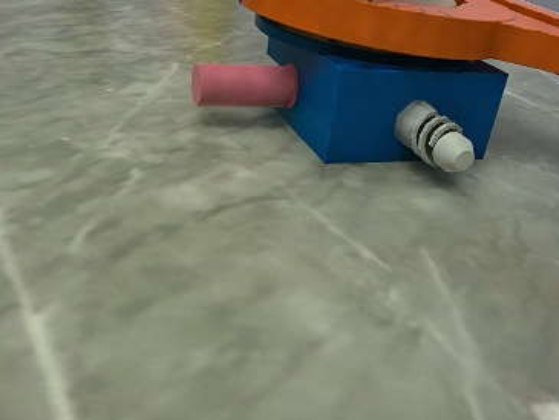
[INFO] the pin at 258,77 distance from the bolt at 438,135: 0.063m
[INFO] lens-to-pin at 258,77 distance: 0.211m
[INFO] point 474,304 distance from lens: 0.142m
[INFO] shallower of point 202,75 and point 23,410: point 23,410
[INFO] point 224,219 or the bolt at 438,135 in front: point 224,219
